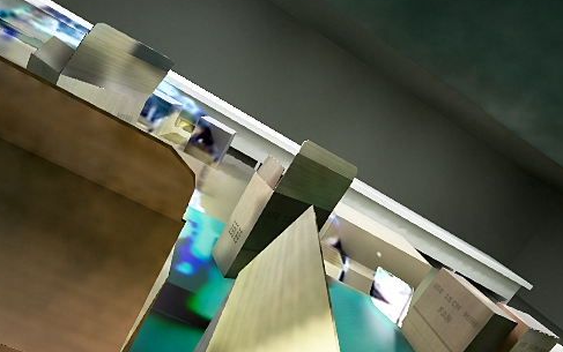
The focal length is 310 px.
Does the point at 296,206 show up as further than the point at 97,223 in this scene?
Yes

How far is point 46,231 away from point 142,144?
0.198 ft

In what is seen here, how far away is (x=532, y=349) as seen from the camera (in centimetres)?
77.3

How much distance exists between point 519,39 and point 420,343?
0.808 metres

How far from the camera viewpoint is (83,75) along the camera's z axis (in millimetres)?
635

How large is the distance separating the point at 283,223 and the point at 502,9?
0.531 meters

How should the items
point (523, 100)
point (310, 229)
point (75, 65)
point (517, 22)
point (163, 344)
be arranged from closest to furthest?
point (310, 229) < point (517, 22) < point (523, 100) < point (163, 344) < point (75, 65)

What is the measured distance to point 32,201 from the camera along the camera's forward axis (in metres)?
0.115

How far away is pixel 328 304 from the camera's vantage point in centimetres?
11.3

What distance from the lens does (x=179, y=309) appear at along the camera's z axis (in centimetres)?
52.6

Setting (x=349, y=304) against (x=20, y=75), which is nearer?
(x=20, y=75)

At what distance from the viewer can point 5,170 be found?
0.111 m

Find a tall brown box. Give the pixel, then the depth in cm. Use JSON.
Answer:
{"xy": [453, 306], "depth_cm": 76.5}

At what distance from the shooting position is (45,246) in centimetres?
12.0

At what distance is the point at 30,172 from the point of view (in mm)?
111

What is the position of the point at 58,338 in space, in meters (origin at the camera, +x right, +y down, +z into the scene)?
(-0.096, 0.071, 0.135)

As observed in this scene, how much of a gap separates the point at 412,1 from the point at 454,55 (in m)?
0.100

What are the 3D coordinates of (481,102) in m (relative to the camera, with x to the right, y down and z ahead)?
(0.313, -0.114, 0.464)
